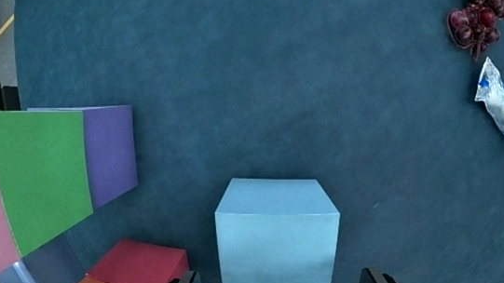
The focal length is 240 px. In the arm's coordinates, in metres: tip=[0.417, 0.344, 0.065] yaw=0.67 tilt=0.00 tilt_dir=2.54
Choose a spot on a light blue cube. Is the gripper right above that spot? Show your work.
Light blue cube: at (262, 251)
Where the gripper would land: (279, 263)
Gap right in the picture ≈ -0.011 m
Gap up in the picture ≈ 0.009 m
Picture right, in the arm's axes = (cos(yaw), sin(yaw)) = (cos(0.67), sin(0.67)) = (0.784, 0.621)
Picture up, in the arm's axes = (-sin(yaw), cos(yaw)) = (-0.621, 0.784)
Move = gap right * picture right + gap up * picture up = -0.011 * (0.784, 0.621) + 0.009 * (-0.621, 0.784) = (-0.014, 0.000) m
Target = tip + move = (0.417, 0.344) + (-0.014, 0.000) = (0.403, 0.344) m
Distance to move = sqrt((-0.014)^2 + 0.000^2) = 0.014 m
Lined up (within 0.02 m)? 0.014 < 0.02, so yes
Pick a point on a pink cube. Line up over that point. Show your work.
Pink cube: at (157, 264)
Where the gripper would land: (279, 263)
Gap right in the picture ≈ -0.102 m
Gap up in the picture ≈ -0.042 m
Picture right, in the arm's axes = (cos(yaw), sin(yaw)) = (cos(0.67), sin(0.67)) = (0.784, 0.621)
Picture up, in the arm's axes = (-sin(yaw), cos(yaw)) = (-0.621, 0.784)
Move = gap right * picture right + gap up * picture up = -0.102 * (0.784, 0.621) + (-0.042) * (-0.621, 0.784) = (-0.054, -0.096) m
Target = tip + move = (0.417, 0.344) + (-0.054, -0.096) = (0.363, 0.248) m
Distance to move = sqrt((-0.054)^2 + (-0.096)^2) = 0.110 m
Lined up before the move (within 0.02 m)? 0.110 >= 0.02, so no
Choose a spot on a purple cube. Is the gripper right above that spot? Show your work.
Purple cube: at (104, 168)
Where the gripper would land: (279, 263)
Gap right in the picture ≈ -0.127 m
Gap up in the picture ≈ 0.049 m
Picture right, in the arm's axes = (cos(yaw), sin(yaw)) = (cos(0.67), sin(0.67)) = (0.784, 0.621)
Picture up, in the arm's axes = (-sin(yaw), cos(yaw)) = (-0.621, 0.784)
Move = gap right * picture right + gap up * picture up = -0.127 * (0.784, 0.621) + 0.049 * (-0.621, 0.784) = (-0.130, -0.040) m
Target = tip + move = (0.417, 0.344) + (-0.130, -0.040) = (0.287, 0.304) m
Distance to move = sqrt((-0.130)^2 + (-0.040)^2) = 0.136 m
Lined up (within 0.02 m)? 0.136 >= 0.02, so no
